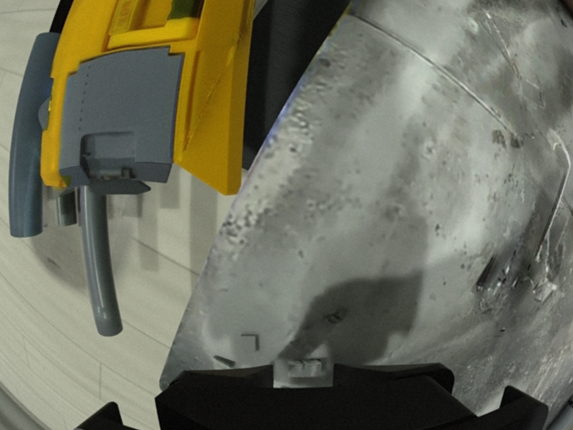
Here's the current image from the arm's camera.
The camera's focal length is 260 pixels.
Prompt: Please report the left/right offset of the short gray pipe at 64,213 from the gripper. Tell me briefly.
Response: 29.3 centimetres left or so.

Prompt: How far forward along the approach axis does the short gray pipe at 64,213 sit relative to the gripper's fingertips? Tell me briefly.
Response: I'd say 10.8 centimetres.

Prompt: How far does the TCP still need to travel forward to reach the level of the long gray pipe at 106,301? Tell me briefly.
Response: Roughly 14.0 centimetres.

Prompt: Distance the end effector must still advance to draw even with the surface at 182,22? Tell me briefly.
Response: Around 1.1 centimetres forward.

Prompt: Calculate the gripper-frame translation, excluding approach, that aligns the gripper with the long gray pipe at 106,301. Tell me briefly.
Response: Shift it 23.9 centimetres left and 0.3 centimetres up.

Prompt: The surface at 232,183: nearer than 7 centimetres to the end effector's fingertips?
Response: nope

Prompt: For the surface at 116,182, what's the left/right correction for the gripper? Tell me briefly.
Response: Around 16.4 centimetres left.

